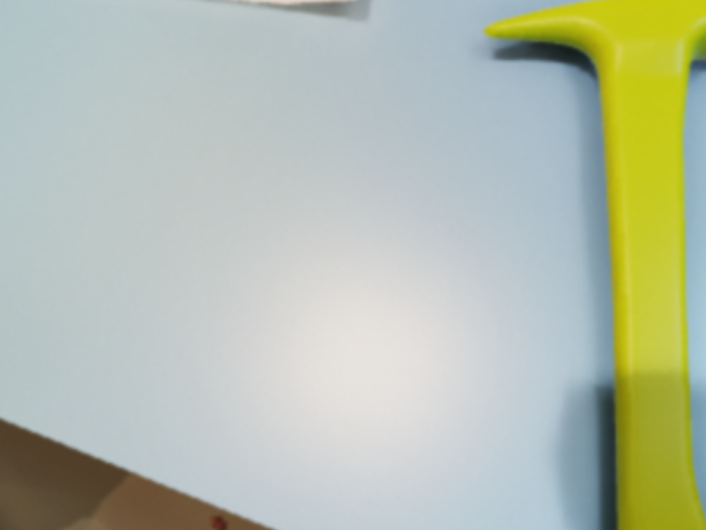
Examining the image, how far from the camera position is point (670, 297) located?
0.106 metres

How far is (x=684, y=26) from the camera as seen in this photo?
4.80 inches

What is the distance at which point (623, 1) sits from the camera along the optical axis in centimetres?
12.9

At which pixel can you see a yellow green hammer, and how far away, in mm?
(656, 436), 98 mm

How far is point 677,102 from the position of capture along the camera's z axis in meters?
0.120
